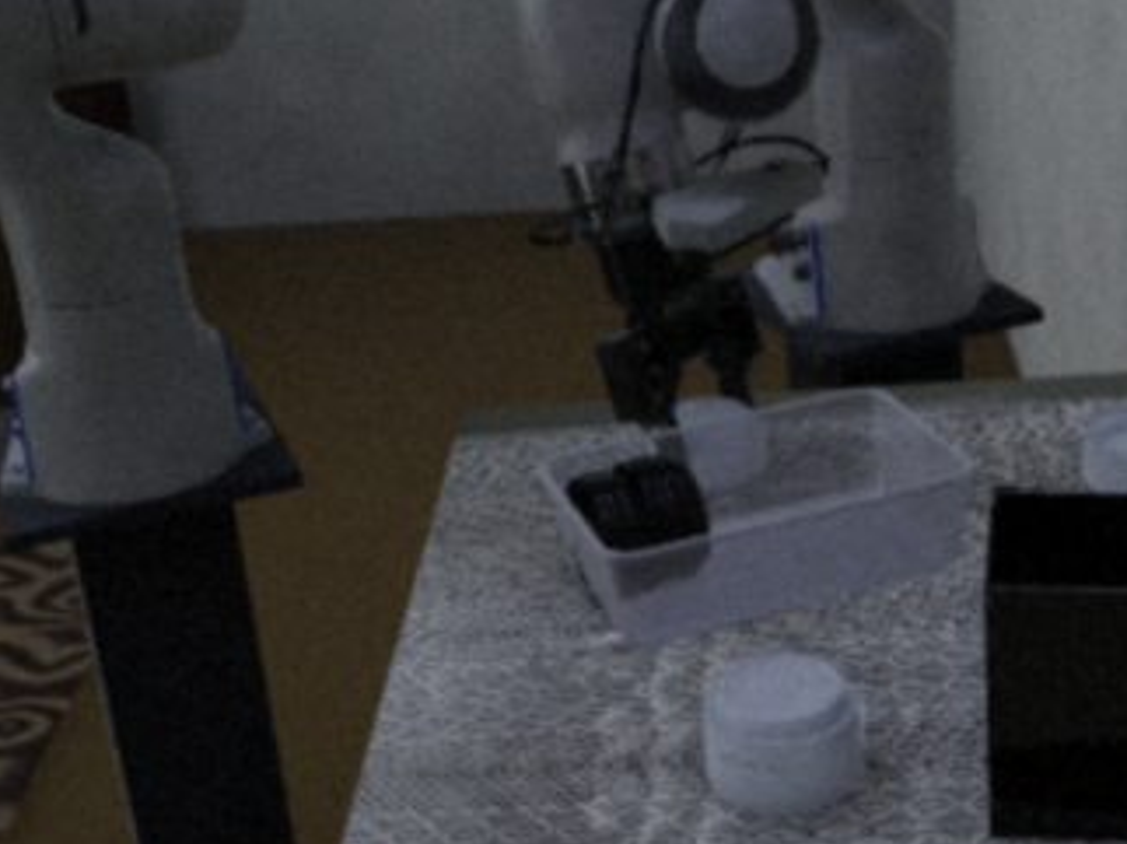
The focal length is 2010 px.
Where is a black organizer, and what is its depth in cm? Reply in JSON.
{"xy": [1100, 604], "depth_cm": 94.9}
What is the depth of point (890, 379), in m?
1.689
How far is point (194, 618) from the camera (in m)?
1.493
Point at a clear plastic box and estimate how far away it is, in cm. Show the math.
Pixel: (775, 537)
Endpoints: (570, 558), (967, 458)
Span in pixels = √((967 − 570)² + (558 − 458)²) = 409 px
Actual span ≈ 25.6 cm
Distance = focal length × actual span / span in pixels = 2010 × 25.6 / 409 = 125.8 cm
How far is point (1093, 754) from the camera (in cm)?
98.5
